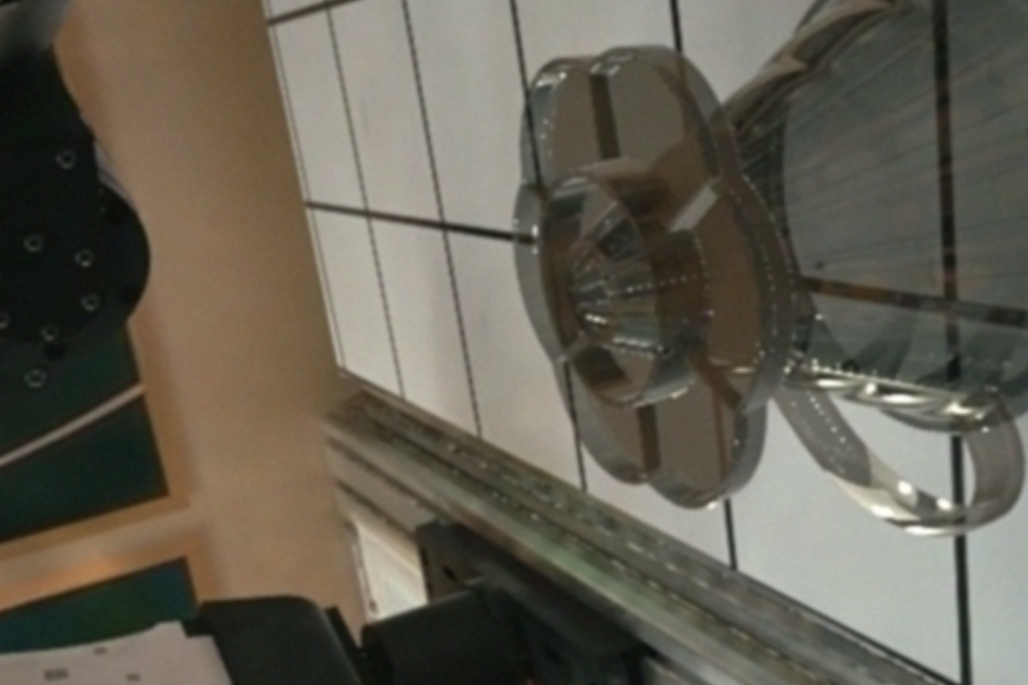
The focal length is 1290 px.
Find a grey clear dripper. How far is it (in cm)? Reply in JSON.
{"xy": [942, 147], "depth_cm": 24.6}
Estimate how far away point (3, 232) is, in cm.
30.7
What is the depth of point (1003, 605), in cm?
30.5
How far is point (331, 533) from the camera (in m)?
0.89
